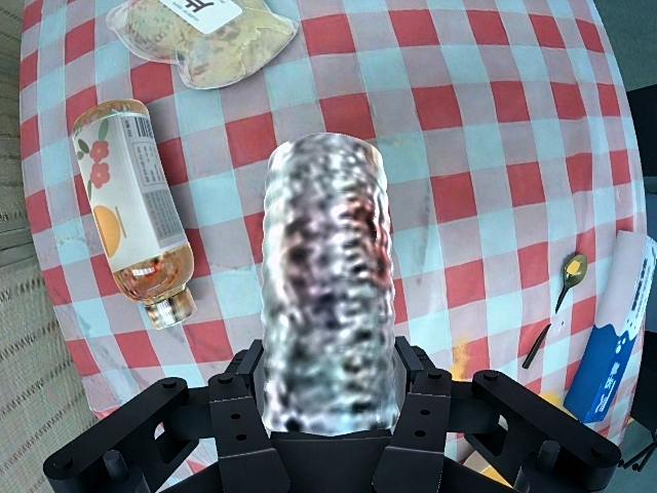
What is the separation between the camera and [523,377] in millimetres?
307

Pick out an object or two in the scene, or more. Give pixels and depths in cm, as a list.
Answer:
- black spoon (580, 265): 28.7 cm
- toothpaste box (638, 249): 25.8 cm
- drink bottle (155, 224): 21.1 cm

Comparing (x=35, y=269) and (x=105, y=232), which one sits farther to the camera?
(x=35, y=269)

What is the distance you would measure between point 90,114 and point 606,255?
1.662ft

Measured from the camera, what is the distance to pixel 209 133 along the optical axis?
25.6 centimetres

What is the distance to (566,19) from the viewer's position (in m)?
0.255

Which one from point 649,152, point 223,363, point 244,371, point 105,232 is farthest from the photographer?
point 649,152

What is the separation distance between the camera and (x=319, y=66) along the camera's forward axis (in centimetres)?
25.2

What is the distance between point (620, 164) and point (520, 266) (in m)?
0.191

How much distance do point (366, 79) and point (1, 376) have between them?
482mm

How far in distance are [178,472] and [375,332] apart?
34.0 cm

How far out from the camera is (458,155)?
27.1cm

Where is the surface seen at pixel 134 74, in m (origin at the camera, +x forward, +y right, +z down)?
(0.240, -0.172, -0.152)

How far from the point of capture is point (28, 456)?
0.794 feet

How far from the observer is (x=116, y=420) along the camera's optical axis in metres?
0.072

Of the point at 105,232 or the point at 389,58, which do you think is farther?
the point at 389,58

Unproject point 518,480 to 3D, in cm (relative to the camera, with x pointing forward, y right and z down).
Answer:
(6.0, 4.7, 5.8)

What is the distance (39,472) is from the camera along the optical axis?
254mm
